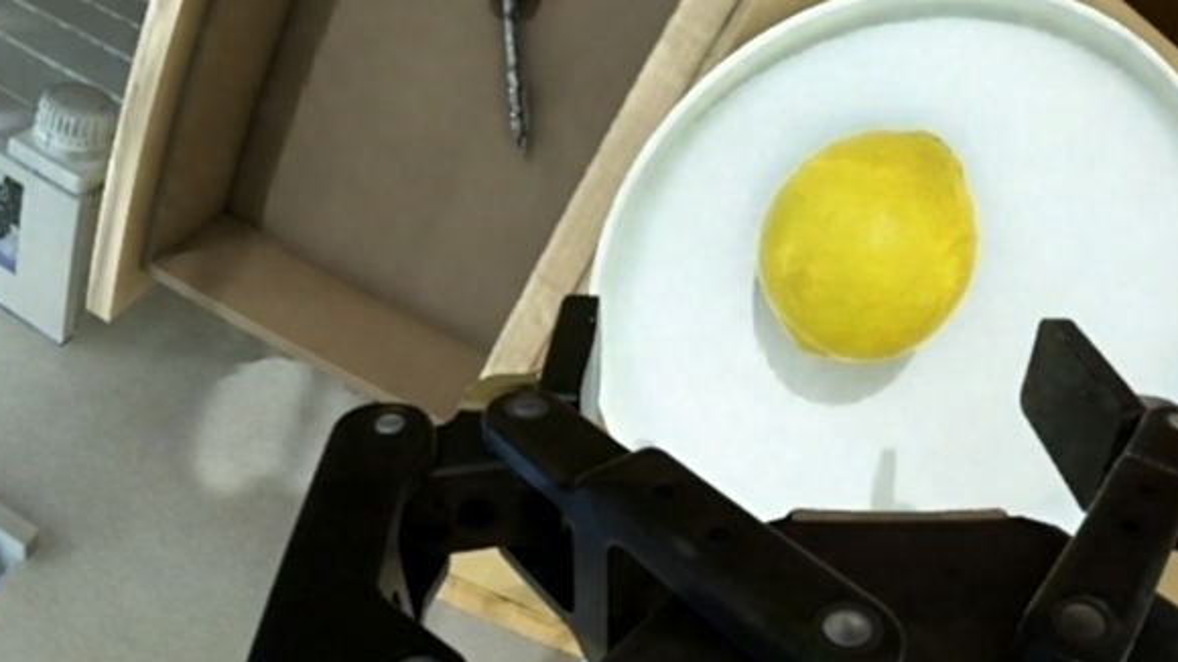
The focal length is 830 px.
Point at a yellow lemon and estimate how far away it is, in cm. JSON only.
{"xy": [896, 248], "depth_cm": 22.3}
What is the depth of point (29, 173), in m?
0.431
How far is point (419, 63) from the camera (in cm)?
45.1
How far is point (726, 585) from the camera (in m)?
0.077
